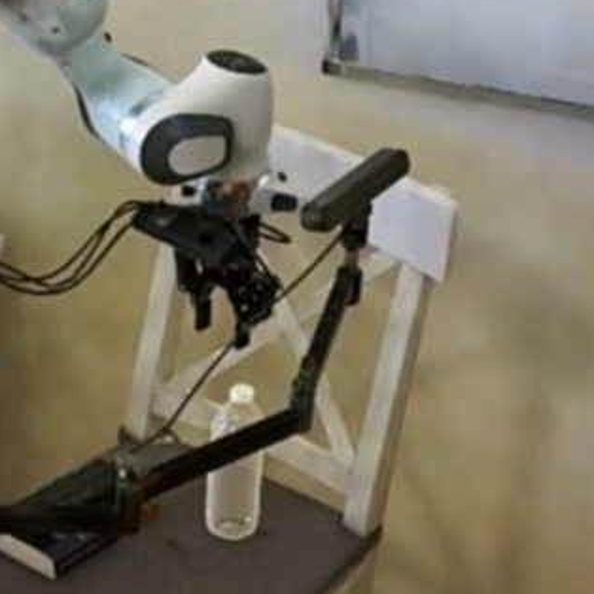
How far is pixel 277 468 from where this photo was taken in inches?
152.49

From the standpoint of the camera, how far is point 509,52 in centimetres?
348.3

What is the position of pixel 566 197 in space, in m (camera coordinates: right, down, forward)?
(0.338, -0.124, 3.572)

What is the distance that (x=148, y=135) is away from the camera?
10.123ft

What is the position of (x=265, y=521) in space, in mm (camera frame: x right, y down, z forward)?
(-38, 274, 3493)

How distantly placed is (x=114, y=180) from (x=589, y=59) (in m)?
0.654

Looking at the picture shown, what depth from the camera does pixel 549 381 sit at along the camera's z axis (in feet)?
12.170

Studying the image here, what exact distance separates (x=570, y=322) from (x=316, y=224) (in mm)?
803

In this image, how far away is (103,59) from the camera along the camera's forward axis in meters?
3.138

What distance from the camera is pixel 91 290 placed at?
12.459 feet

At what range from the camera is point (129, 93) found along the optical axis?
3134mm

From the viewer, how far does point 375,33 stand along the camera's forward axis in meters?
3.511
